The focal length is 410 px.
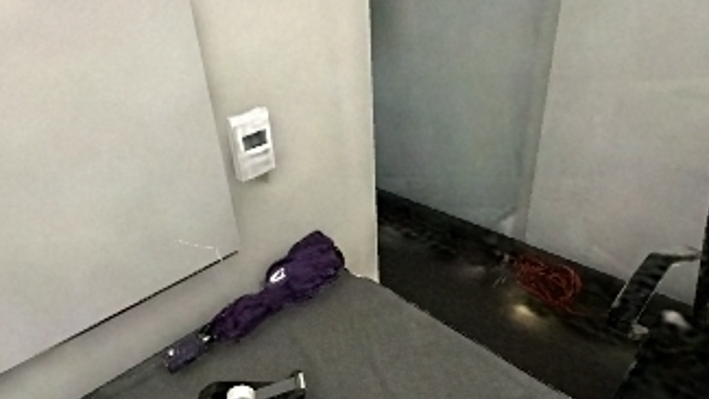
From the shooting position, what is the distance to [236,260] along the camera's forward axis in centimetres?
79.4

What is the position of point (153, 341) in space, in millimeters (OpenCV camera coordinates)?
(-392, 264, 703)

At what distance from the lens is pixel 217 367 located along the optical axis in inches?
27.40

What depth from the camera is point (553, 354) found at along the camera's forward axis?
168.4 centimetres

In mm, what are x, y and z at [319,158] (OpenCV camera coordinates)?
(-102, -93, 880)

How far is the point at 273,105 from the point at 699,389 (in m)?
1.034

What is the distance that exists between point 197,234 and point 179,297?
0.130 m

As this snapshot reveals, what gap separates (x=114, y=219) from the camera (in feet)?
1.880

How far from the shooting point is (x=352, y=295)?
2.847 feet

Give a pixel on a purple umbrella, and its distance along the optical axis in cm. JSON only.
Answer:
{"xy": [304, 275], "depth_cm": 82.5}

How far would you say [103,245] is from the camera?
57.2cm

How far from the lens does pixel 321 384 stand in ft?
2.236

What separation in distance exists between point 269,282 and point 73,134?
46.5cm

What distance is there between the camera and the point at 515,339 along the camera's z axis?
5.703ft

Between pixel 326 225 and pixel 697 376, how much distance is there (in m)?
0.824
